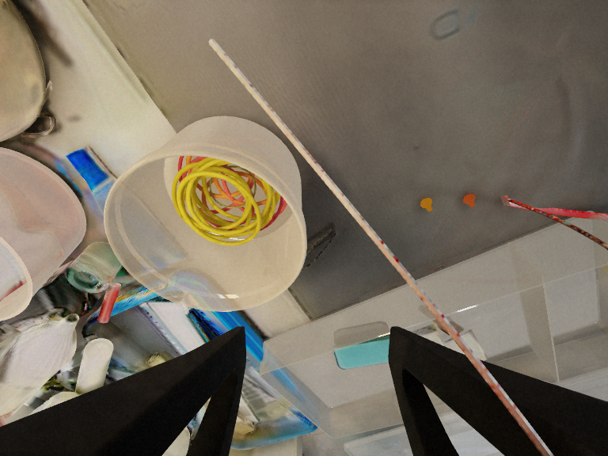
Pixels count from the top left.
For the fingers to line up with the translucent green cylinder, the hand should shift 11.8 cm to the left.
For the fingers to line up with the flat blue strip at (100,184), the hand should shift 9.8 cm to the left.
For the fingers to line up with point (371,286), the hand should shift 3.6 cm to the right.
For the fingers to line up with point (374,358), the hand should shift 4.4 cm to the right.
For the fingers to line up with point (105,280), the hand should shift 10.4 cm to the left.
Seen from the hand camera, aiming at the flat blue strip at (100,184) calls for a shift up.
